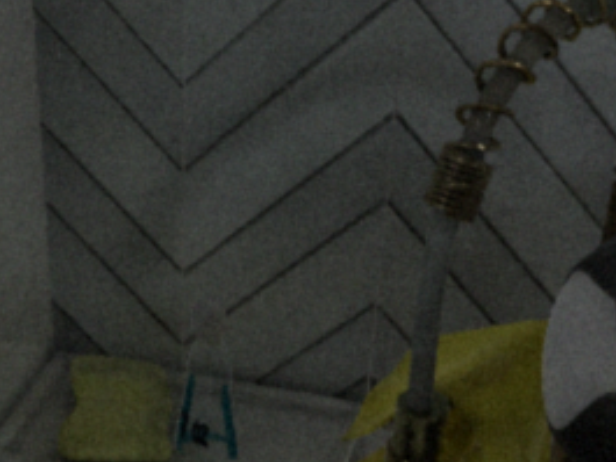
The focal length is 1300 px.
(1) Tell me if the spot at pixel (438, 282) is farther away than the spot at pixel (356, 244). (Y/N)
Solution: N
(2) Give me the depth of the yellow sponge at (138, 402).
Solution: approx. 952 mm
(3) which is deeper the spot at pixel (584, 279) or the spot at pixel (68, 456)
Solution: the spot at pixel (68, 456)
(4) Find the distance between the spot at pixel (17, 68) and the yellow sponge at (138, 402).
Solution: approx. 254 mm
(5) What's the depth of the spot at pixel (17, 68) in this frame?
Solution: approx. 897 mm
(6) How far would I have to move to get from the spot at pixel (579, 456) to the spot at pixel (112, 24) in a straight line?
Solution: approx. 533 mm
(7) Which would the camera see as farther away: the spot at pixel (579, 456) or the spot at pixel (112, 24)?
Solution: the spot at pixel (112, 24)
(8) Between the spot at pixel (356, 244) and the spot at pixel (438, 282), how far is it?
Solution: approx. 322 mm
